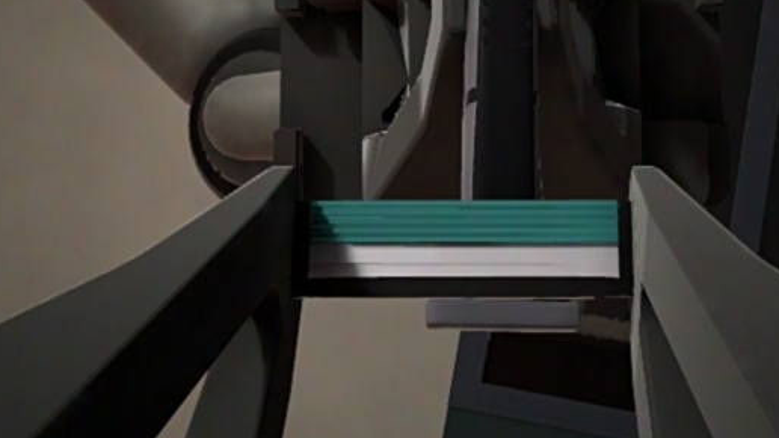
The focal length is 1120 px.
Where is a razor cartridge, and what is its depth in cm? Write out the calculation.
Position in the image: (530, 245)
Endpoints: (291, 249), (632, 249)
Apparent size = 632 − 291 = 341 px
Actual size ≈ 3.9 cm
Depth = focal length × actual size / apparent size = 1120 × 3.9 / 341 = 12.8 cm
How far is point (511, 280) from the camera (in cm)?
12.6
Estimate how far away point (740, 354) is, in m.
0.077
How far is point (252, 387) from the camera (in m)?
0.116
